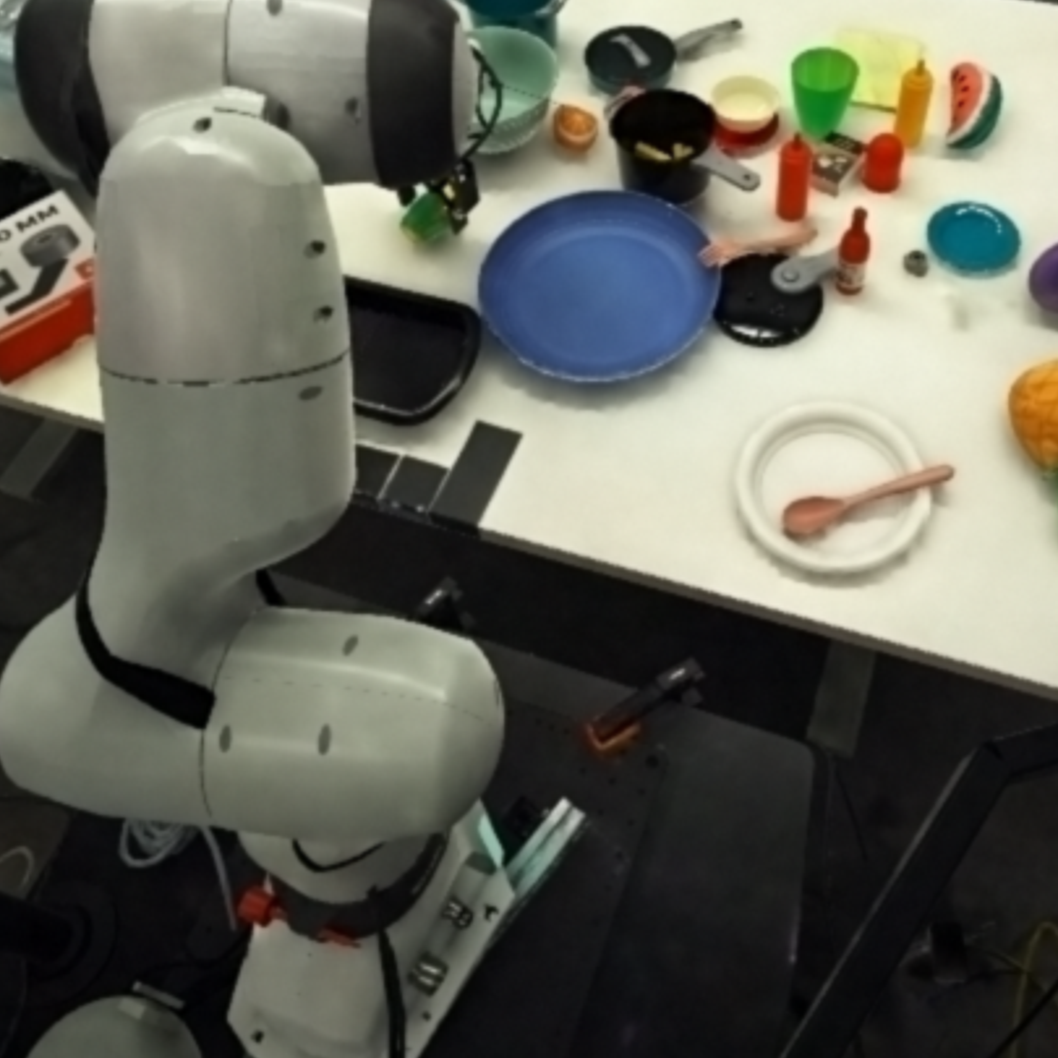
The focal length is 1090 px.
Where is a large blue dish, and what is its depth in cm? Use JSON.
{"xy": [581, 320], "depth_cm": 113.2}
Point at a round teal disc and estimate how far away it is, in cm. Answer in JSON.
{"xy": [952, 228], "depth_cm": 119.0}
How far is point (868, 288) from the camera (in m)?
1.150
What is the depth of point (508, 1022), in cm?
80.3
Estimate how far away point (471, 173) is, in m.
1.113
